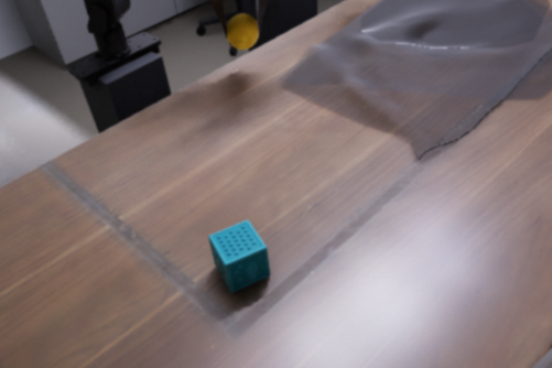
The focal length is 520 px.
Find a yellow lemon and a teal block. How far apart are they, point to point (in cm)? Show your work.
Yellow lemon: at (240, 29), depth ≈ 93.0 cm
Teal block: at (241, 252), depth ≈ 61.0 cm
Difference in the image plane ≈ 36.5 cm
Depth difference = 93.0 - 61.0 = 32.0 cm
Total distance = sqrt(difference in the image plane^2 + depth difference^2) = sqrt(36.5^2 + 32.0^2) = 48.5 cm
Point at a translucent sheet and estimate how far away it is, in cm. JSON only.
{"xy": [414, 90], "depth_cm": 90.6}
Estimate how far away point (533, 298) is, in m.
0.585
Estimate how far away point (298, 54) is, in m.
1.057
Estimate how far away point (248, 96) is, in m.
0.961
